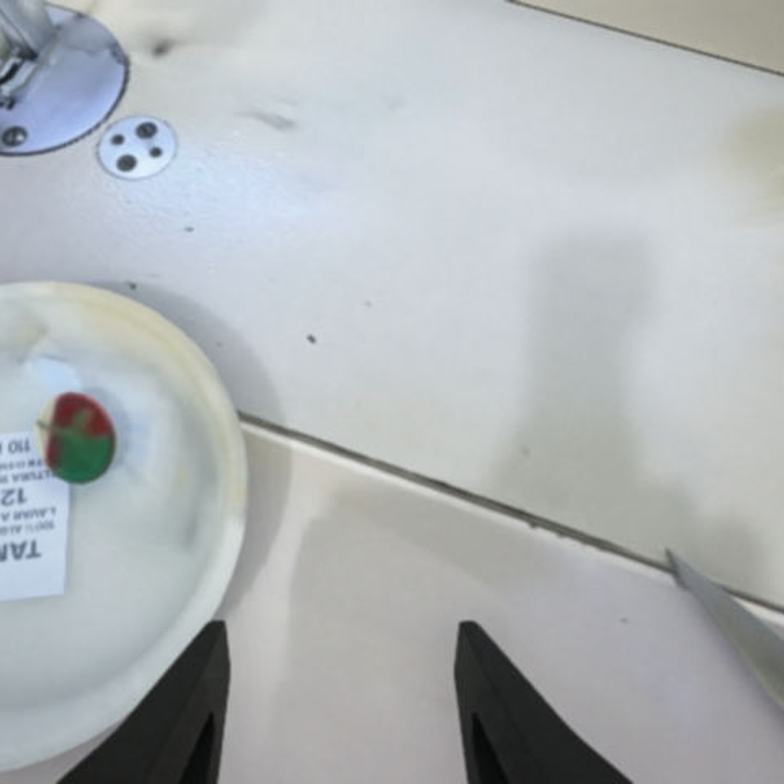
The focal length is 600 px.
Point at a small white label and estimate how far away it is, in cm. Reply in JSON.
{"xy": [4, 477], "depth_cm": 15.3}
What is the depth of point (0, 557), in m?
0.146
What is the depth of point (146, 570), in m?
0.148
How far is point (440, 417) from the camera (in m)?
0.165
